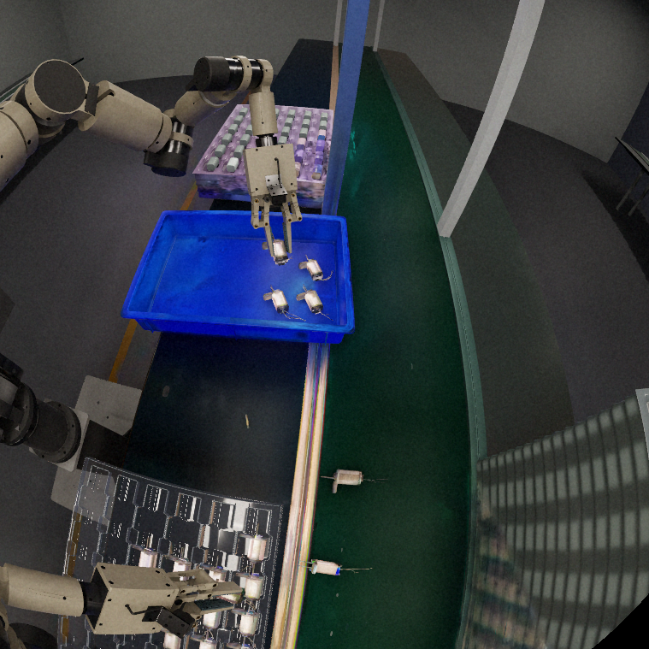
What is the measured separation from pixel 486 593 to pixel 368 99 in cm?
180.9

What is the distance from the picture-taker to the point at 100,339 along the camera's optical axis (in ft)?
4.333

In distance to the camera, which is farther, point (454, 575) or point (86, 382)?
point (86, 382)

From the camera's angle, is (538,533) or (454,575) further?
(454,575)

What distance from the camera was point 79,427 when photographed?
522mm

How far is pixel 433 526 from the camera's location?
0.491 metres

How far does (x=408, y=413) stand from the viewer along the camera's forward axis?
59.5 centimetres

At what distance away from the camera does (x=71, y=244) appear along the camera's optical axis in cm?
156.6

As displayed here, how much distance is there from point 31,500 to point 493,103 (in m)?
2.101

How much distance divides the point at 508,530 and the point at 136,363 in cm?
146.2

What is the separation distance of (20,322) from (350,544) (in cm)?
193.7

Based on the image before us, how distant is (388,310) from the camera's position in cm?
70.4

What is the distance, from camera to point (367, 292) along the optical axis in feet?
2.369

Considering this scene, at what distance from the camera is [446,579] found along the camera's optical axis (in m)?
0.439

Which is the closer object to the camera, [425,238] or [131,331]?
[425,238]

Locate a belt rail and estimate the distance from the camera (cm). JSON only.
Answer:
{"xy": [288, 625], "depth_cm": 37.6}

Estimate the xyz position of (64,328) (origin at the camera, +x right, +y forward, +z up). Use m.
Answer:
(-1.331, 1.307, -0.067)

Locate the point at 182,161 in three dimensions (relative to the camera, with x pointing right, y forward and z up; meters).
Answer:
(-0.286, 0.557, 0.328)
